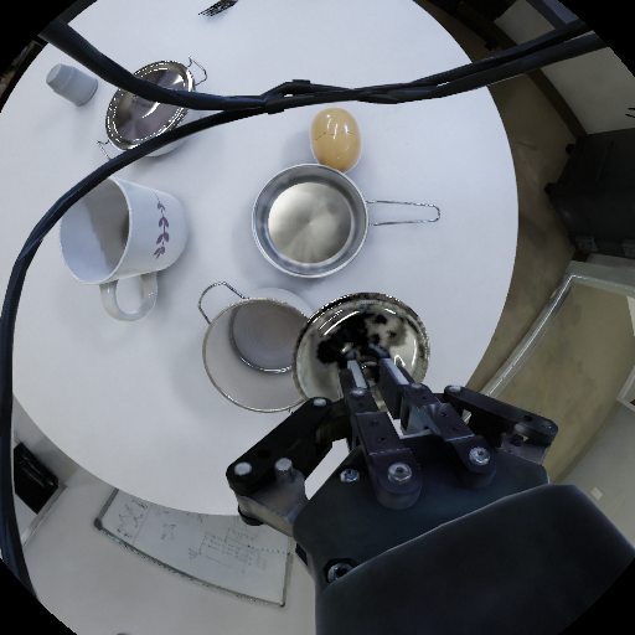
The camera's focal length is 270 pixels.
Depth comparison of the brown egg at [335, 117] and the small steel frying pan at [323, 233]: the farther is the small steel frying pan.
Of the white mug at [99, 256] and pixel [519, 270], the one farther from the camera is pixel [519, 270].
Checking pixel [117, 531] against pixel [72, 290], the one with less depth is pixel [72, 290].
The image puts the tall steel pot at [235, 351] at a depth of 0.268 meters.
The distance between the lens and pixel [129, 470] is 0.316 meters.
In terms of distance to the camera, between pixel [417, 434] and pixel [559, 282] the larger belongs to pixel [559, 282].
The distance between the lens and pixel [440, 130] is 0.220 meters.
